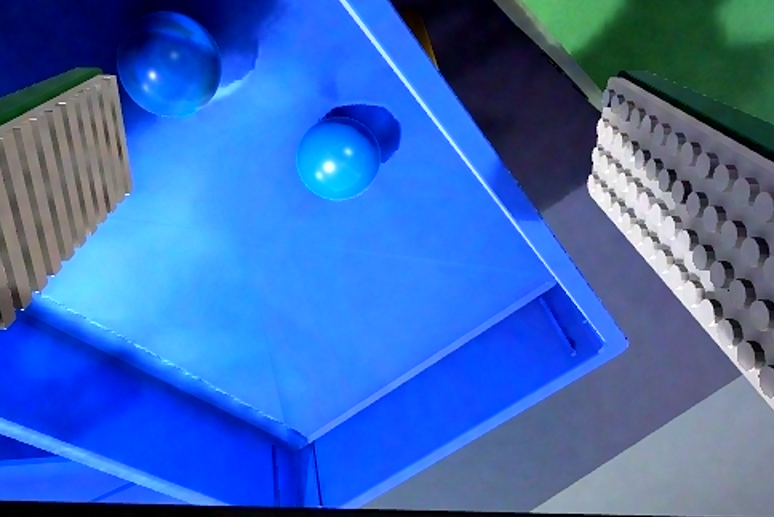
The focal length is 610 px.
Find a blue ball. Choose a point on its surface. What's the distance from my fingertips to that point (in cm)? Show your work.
Where the fingertips would meet: at (357, 115), depth ≈ 12.1 cm
Blue ball: at (333, 162), depth ≈ 42.8 cm
Ahead = object depth − fingertip depth = 42.8 − 12.1 = 30.7 cm
Right of the fingertips ≈ -1.3 cm
Down from the fingertips ≈ -1.3 cm
Total distance = √(ahead² + right² + down²) = √(30.7² + (-1.3)² + (-1.3)²) = 30.8 cm
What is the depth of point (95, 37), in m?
0.395
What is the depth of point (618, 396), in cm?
155.0
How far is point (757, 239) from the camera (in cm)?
6.3
